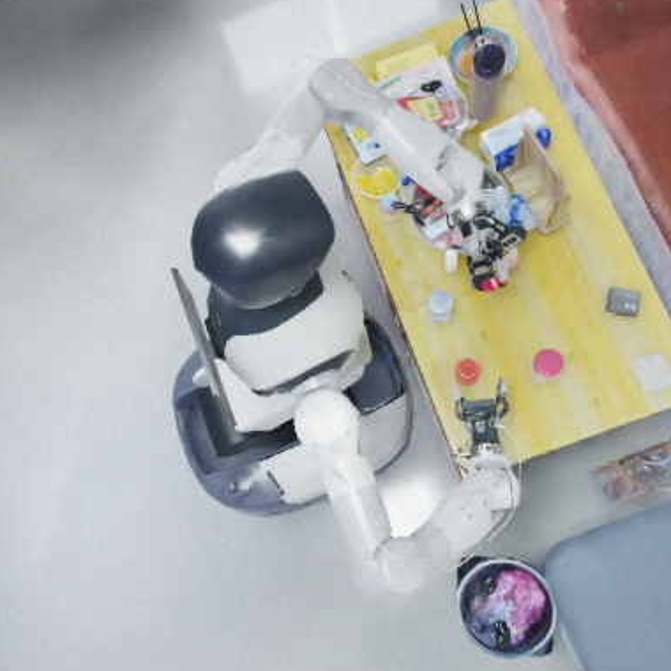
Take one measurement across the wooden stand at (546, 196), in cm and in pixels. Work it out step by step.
True size ≈ 22.8 cm
Edges: (515, 147), (564, 224)
Apparent size = √((564 − 515)² + (224 − 147)²) = 91 px
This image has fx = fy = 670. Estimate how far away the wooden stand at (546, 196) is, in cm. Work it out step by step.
Depth = focal length × true size / apparent size = 670 × 22.8 / 91 = 167.9 cm
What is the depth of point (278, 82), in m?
2.667
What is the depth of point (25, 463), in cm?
248.3
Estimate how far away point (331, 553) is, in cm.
224.6
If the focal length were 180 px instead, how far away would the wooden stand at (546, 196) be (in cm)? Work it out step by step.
Depth = focal length × true size / apparent size = 180 × 22.8 / 91 = 45.1 cm
